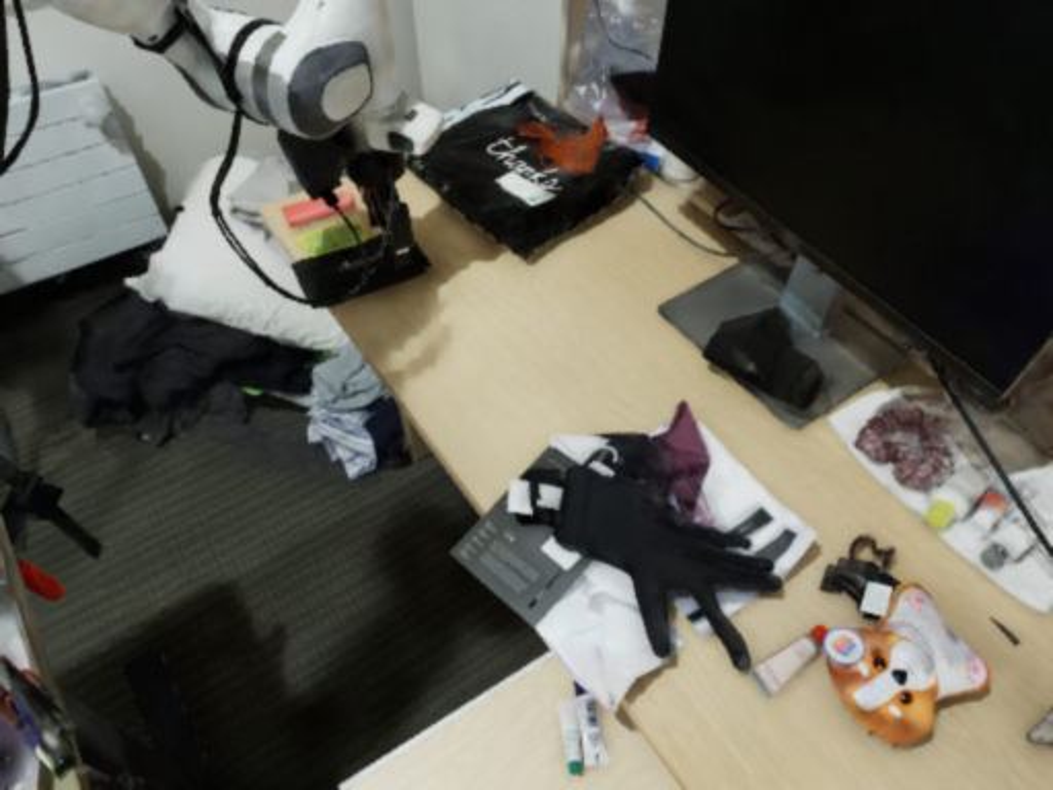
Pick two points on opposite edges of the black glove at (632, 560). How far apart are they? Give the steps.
Physical size ≈ 22.8 cm
Edge pixels: (508, 496), (719, 606)
Size in pixels = √((719 − 508)² + (606 − 496)²) = 238 px
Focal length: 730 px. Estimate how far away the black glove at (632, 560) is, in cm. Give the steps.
Depth = focal length × physical size / size in pixels = 730 × 22.8 / 238 = 69.9 cm
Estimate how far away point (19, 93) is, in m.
1.672
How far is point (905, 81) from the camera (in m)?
0.627
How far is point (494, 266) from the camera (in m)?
1.036
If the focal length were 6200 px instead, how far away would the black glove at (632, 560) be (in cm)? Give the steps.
Depth = focal length × physical size / size in pixels = 6200 × 22.8 / 238 = 593.9 cm
